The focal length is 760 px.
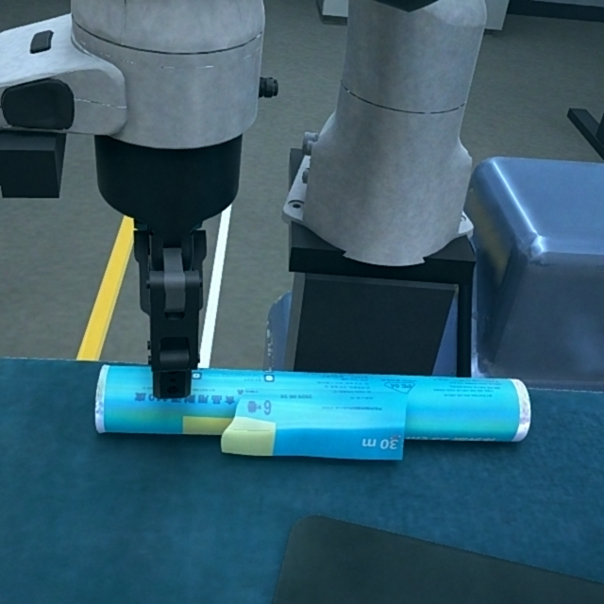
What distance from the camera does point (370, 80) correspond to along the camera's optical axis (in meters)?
0.61

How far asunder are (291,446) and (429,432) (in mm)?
98

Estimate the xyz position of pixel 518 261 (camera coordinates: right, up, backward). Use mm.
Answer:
(214, 40, -753)

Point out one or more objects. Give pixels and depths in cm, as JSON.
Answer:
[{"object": "blue cylinder", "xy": [322, 420], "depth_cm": 50.1}]

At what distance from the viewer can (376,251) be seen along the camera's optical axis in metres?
0.68

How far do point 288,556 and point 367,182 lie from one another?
13.09 inches

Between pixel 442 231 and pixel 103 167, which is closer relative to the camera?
pixel 103 167

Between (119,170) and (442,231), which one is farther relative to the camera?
(442,231)

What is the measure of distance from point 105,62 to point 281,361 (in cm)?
84.2

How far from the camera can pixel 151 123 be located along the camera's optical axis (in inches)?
13.46

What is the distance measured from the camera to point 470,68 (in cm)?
62.0

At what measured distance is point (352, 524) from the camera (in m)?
0.48

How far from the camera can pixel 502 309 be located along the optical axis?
2.588ft

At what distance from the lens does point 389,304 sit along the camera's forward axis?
28.19 inches

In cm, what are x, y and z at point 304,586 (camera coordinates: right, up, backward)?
(0.1, -16.4, -44.1)

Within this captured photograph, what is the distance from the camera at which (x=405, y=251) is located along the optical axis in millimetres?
687

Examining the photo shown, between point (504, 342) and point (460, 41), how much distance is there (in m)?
0.34

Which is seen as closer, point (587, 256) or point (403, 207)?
point (403, 207)
